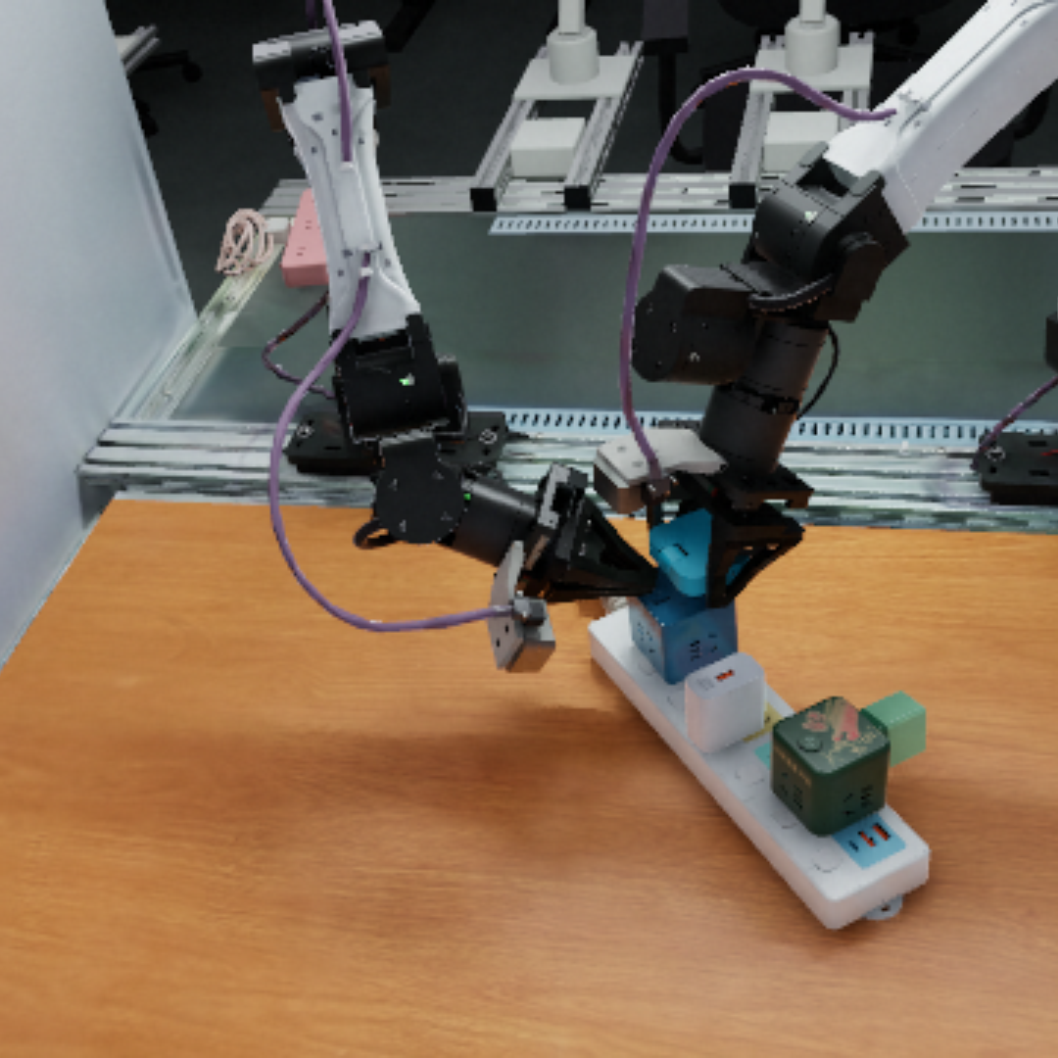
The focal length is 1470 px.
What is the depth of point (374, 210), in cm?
100.2
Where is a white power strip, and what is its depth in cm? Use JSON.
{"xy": [868, 883], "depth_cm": 90.0}
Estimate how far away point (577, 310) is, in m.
1.538
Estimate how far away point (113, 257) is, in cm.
148.7
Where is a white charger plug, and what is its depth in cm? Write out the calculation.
Position in the image: (709, 709)
Edge pixels: (724, 658), (724, 745)
Span in the image = 745 - 658 = 87 px
Physical span ≈ 6.0 cm
Depth = focal length × physical span / span in the image = 1470 × 6.0 / 87 = 101.4 cm
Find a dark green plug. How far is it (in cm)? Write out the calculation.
Position in the image: (818, 753)
Edge pixels: (802, 710), (858, 821)
Span in the image = √((858 - 802)² + (821 - 710)²) = 124 px
Physical span ≈ 7.7 cm
Depth = focal length × physical span / span in the image = 1470 × 7.7 / 124 = 91.3 cm
